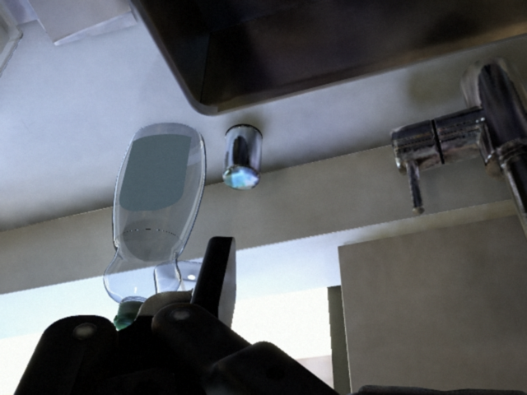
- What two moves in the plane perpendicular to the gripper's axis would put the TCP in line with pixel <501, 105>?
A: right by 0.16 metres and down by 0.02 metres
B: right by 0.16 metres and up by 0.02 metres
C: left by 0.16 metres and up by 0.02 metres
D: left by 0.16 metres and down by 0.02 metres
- A
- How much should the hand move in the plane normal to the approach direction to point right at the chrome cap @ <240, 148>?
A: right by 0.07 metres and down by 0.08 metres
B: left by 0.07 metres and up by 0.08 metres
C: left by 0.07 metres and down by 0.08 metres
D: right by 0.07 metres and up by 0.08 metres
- C
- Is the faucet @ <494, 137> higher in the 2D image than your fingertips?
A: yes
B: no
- A
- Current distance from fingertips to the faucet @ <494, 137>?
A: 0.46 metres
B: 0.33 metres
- B
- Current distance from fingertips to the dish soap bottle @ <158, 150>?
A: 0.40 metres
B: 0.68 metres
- A
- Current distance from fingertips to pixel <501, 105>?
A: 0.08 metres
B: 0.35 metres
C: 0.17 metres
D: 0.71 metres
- B
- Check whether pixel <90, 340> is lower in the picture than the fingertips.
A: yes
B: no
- A
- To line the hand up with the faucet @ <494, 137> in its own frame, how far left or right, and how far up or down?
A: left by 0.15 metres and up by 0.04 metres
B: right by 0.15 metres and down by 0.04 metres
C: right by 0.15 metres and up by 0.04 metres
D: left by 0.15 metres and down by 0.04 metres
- B
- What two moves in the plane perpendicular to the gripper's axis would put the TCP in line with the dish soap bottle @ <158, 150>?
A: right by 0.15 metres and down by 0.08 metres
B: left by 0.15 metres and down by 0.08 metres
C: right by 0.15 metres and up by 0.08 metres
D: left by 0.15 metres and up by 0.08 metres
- B
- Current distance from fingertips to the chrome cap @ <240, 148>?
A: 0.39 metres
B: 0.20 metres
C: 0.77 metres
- A
